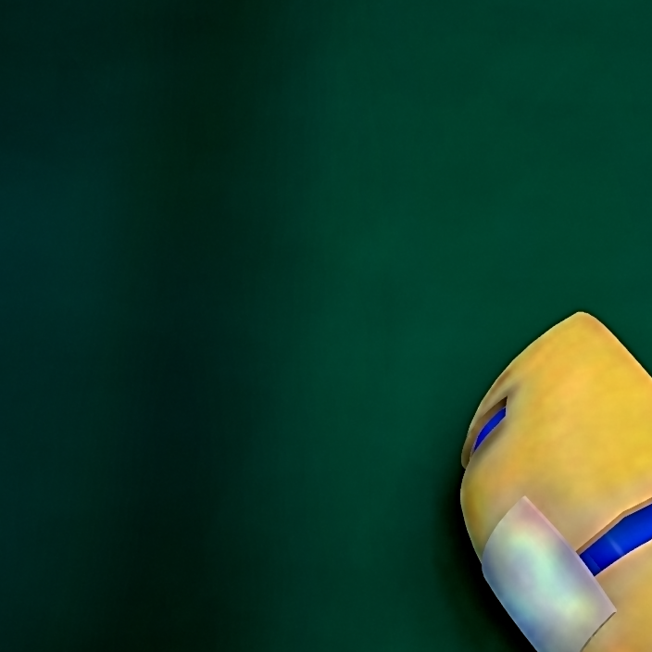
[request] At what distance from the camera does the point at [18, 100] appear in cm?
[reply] 56.4cm.
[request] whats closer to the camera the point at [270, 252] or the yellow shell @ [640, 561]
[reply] The yellow shell @ [640, 561].
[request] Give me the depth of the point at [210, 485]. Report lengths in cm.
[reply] 48.1cm.
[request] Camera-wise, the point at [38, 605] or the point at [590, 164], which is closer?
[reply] The point at [38, 605].
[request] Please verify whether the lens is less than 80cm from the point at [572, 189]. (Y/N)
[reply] Y.
